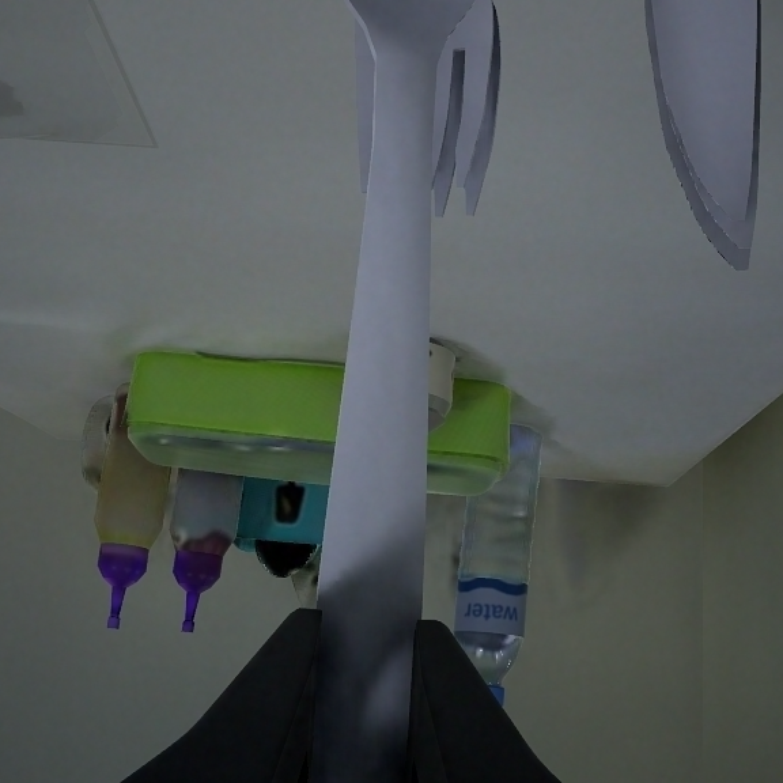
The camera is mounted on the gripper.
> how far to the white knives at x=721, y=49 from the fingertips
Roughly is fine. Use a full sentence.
Measured at the fingertips, my distance to the white knives at x=721, y=49 is 0.11 m.
